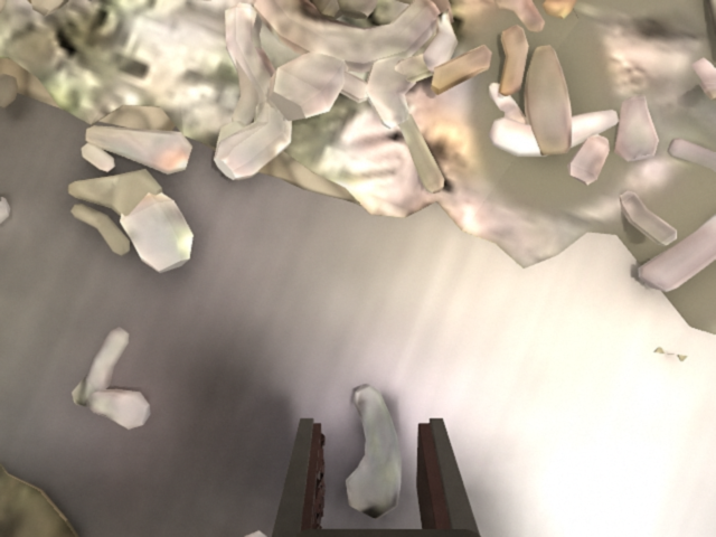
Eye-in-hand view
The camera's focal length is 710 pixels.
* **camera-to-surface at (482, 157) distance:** 22.3 cm
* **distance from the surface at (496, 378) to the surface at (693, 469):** 6.6 cm
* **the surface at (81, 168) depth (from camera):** 22.4 cm
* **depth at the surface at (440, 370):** 21.9 cm
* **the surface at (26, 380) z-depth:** 21.8 cm
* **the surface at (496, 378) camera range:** 21.9 cm
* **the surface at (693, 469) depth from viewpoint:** 21.7 cm
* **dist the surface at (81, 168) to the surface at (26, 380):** 6.8 cm
